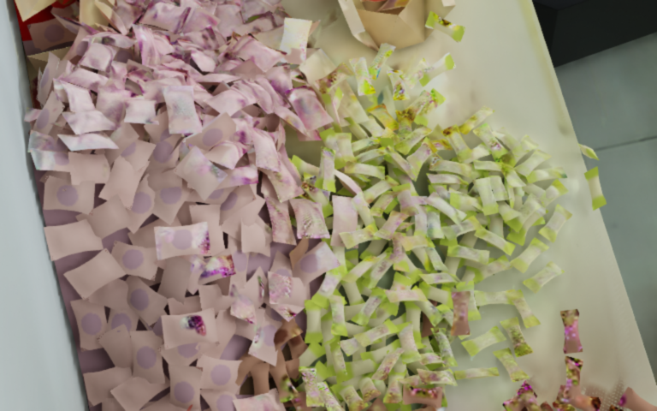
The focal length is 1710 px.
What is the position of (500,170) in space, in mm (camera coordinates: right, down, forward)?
(227, -46, 2252)

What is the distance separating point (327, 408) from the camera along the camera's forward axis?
2087mm

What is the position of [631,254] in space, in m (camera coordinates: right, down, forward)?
(0.535, 0.087, 3.016)

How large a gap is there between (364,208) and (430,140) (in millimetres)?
160

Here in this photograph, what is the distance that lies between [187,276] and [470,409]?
39.4 cm

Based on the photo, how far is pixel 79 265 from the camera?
2092 mm

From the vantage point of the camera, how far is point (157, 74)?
7.138 ft

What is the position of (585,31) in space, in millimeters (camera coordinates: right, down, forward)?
(461, -312, 3061)

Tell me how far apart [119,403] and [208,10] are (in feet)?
1.89

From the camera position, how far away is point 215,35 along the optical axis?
2304mm

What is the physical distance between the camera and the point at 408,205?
86.49 inches

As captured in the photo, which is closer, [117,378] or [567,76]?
[117,378]

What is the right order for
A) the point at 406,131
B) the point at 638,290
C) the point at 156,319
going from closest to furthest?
1. the point at 156,319
2. the point at 406,131
3. the point at 638,290

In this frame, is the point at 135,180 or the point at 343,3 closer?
the point at 135,180

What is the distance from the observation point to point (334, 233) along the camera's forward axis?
2160 mm

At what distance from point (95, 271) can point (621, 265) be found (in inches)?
48.63

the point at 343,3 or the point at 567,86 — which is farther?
the point at 567,86

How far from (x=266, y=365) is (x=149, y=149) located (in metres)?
0.30

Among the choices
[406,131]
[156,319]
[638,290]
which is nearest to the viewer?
[156,319]

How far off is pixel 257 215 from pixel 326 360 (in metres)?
0.20

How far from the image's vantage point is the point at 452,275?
219.1 cm

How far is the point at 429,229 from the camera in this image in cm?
219.3

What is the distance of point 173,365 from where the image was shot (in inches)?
80.90
